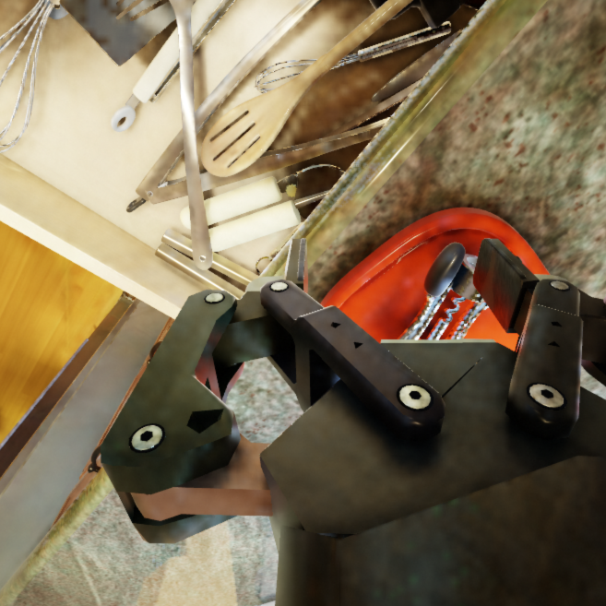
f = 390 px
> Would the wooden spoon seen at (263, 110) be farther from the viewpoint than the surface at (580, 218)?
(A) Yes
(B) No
A
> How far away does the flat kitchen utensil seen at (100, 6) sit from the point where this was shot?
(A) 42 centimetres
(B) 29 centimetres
B
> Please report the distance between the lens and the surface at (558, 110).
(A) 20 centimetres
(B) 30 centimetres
A
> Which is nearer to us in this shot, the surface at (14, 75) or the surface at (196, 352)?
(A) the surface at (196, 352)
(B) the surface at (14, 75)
A
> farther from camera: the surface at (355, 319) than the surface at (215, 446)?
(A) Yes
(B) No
A
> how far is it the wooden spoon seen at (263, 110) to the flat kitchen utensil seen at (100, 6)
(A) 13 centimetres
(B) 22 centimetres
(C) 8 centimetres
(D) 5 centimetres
A
